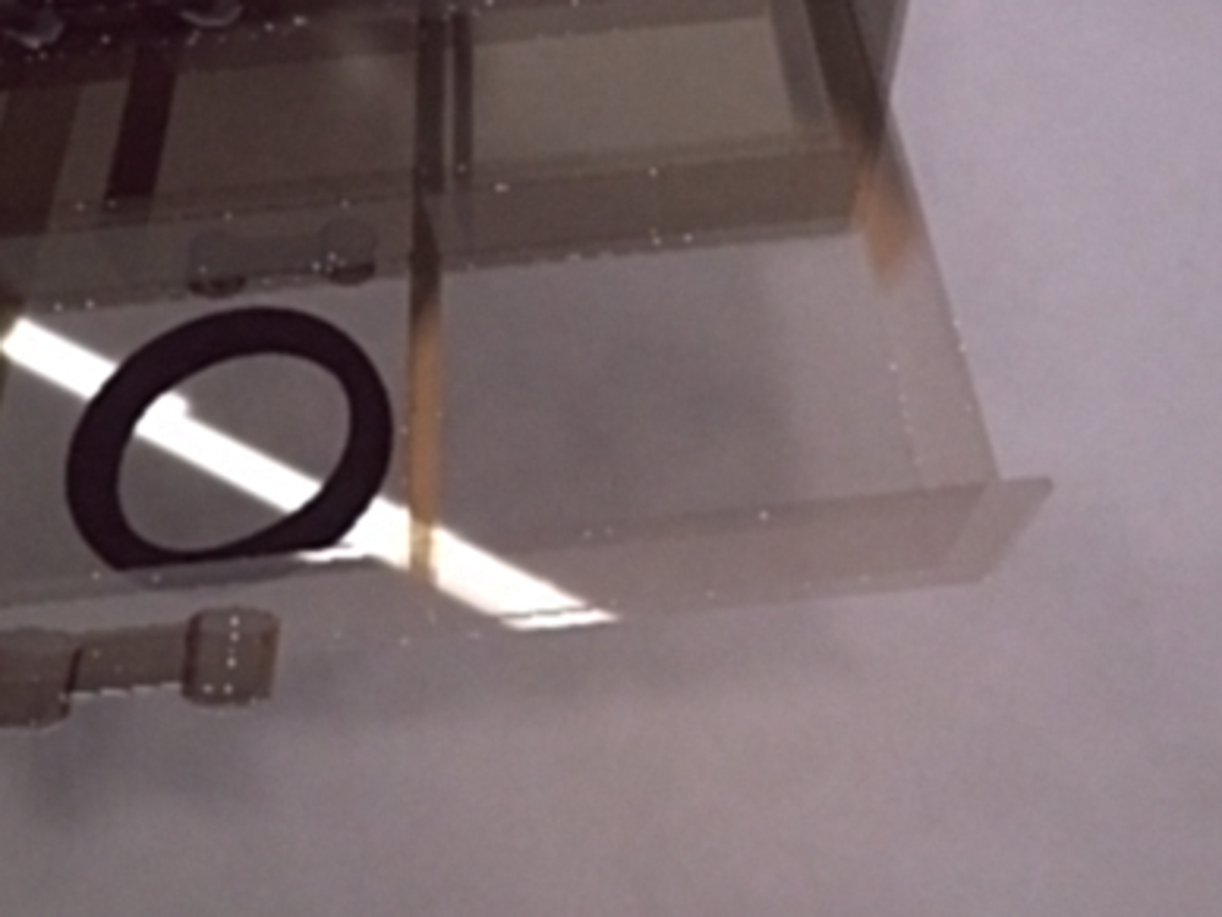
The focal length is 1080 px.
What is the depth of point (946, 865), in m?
0.166
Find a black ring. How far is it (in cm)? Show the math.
Location: (360, 379)
Endpoints: (69, 450), (393, 417)
Span in the image = √((393 - 69)² + (450 - 417)²) = 326 px
Real span ≈ 4.7 cm
Distance = focal length × real span / span in the image = 1080 × 4.7 / 326 = 15.6 cm
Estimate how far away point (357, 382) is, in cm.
16.1
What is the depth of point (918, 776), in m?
0.173
